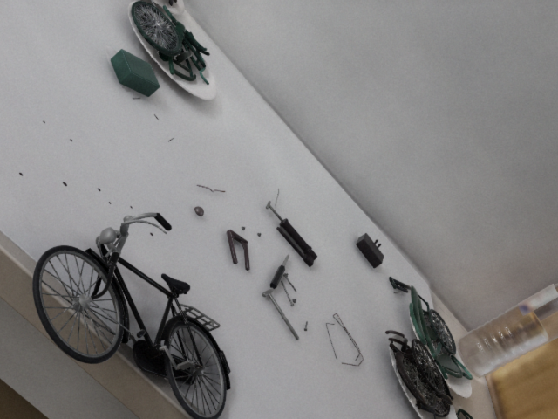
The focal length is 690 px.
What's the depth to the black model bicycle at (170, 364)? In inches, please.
about 16.7 inches

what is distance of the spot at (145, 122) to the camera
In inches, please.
about 24.8 inches

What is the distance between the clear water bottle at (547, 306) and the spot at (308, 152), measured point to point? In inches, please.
about 15.5 inches

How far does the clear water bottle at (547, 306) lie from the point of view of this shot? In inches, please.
about 37.6 inches

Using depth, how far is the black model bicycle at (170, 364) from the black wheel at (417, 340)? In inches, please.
about 17.3 inches

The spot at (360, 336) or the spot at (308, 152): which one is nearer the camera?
the spot at (360, 336)

